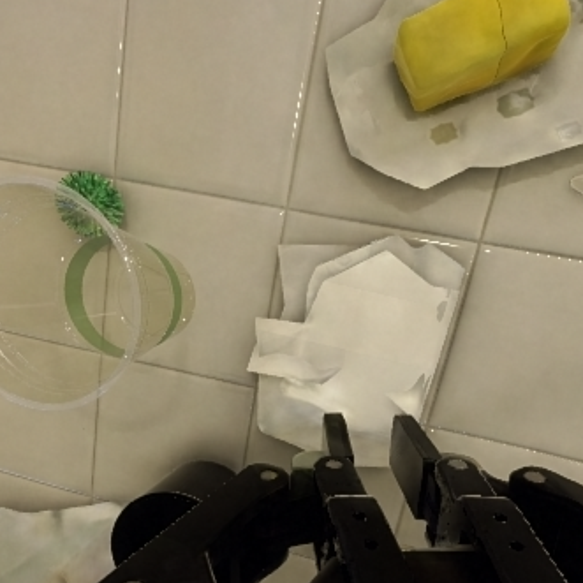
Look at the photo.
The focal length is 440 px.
Operator: How far is the clear cup at pixel x=64, y=330 from where the picture was taken in centimetres? Digits only.
Robot: 24.7
Operator: How far is the yellow butter at pixel x=464, y=22 from where the picture was taken in centimetres? Digits only.
Robot: 23.5
Operator: How far is pixel x=531, y=129 from where the picture was taken in centimetres? Digits only.
Robot: 24.8
